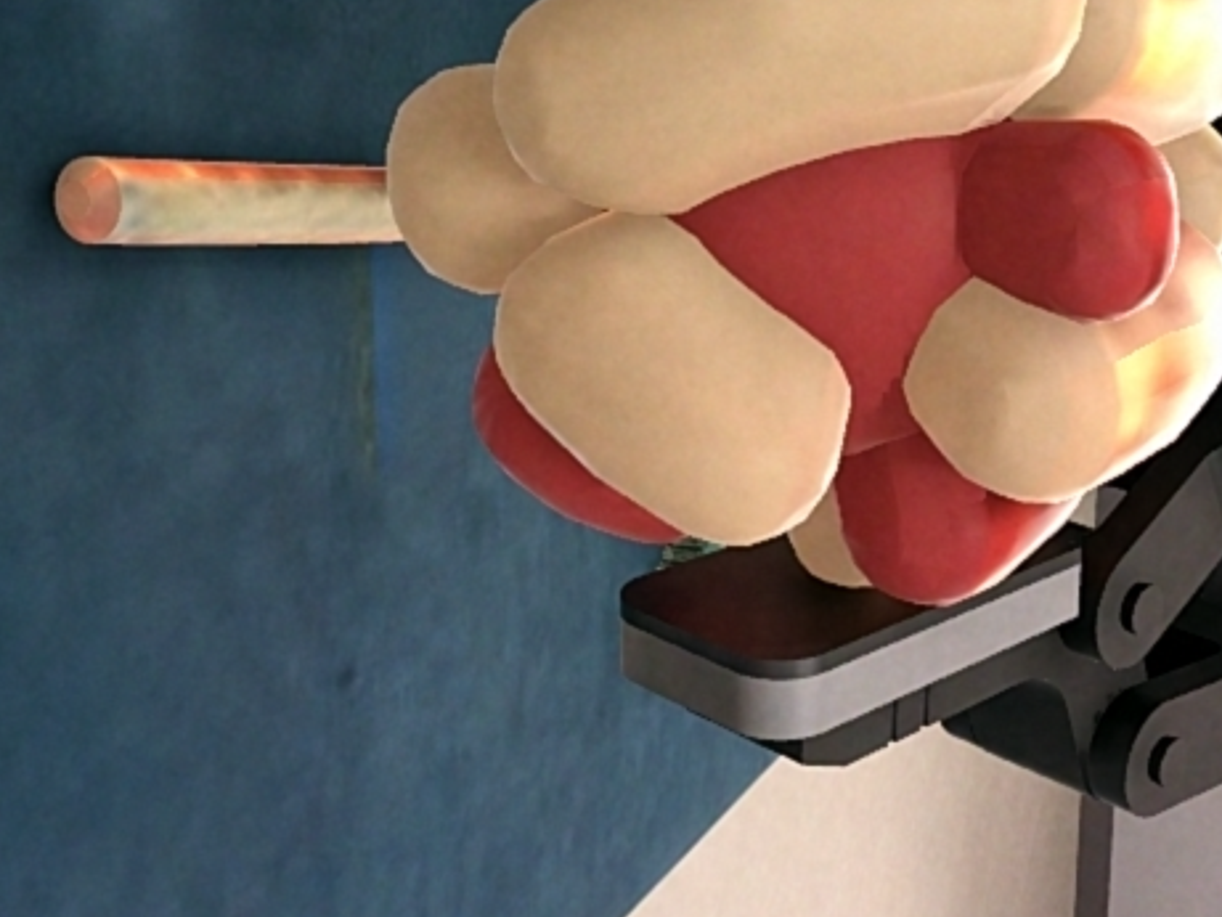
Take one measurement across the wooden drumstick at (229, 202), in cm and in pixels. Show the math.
Actual size ≈ 1.5 cm
Edge pixels: (229, 162), (229, 243)
Size in pixels = 243 − 162 = 81 px
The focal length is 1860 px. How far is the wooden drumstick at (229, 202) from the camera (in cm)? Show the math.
Distance = focal length × actual size / size in pixels = 1860 × 1.5 / 81 = 34.4 cm
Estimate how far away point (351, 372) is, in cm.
39.5
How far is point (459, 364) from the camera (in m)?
0.433
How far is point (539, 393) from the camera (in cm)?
12.8
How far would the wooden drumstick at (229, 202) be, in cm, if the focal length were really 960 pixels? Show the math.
Distance = focal length × actual size / size in pixels = 960 × 1.5 / 81 = 17.8 cm
